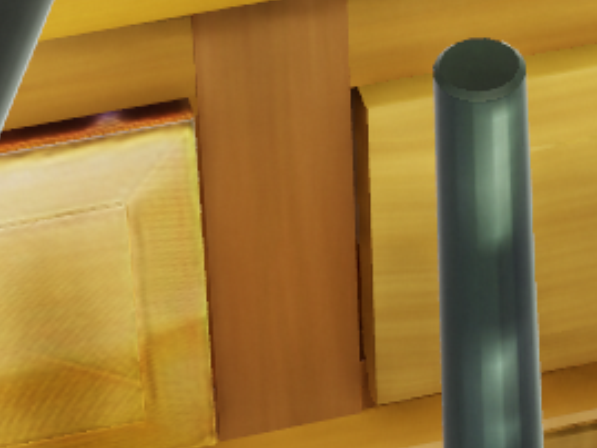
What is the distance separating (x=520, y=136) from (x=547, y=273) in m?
0.43

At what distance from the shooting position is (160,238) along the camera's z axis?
1.50 meters

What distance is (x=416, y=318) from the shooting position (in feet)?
5.10

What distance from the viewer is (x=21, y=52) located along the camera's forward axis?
1.17m

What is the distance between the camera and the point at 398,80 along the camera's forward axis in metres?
1.50

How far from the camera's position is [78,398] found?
153.5 cm

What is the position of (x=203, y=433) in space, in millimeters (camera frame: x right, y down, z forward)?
(-35, 78, 1571)

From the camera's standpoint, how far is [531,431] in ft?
3.93

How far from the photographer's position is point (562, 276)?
1.55m

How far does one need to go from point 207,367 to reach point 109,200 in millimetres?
100

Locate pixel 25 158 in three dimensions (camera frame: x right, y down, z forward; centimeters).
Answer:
(-9.4, -2.3, 146.2)

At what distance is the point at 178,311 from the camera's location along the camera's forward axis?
5.003 ft

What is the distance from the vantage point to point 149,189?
1.48 metres

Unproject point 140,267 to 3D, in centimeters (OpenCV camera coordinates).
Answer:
(-5.6, 1.5, 150.3)
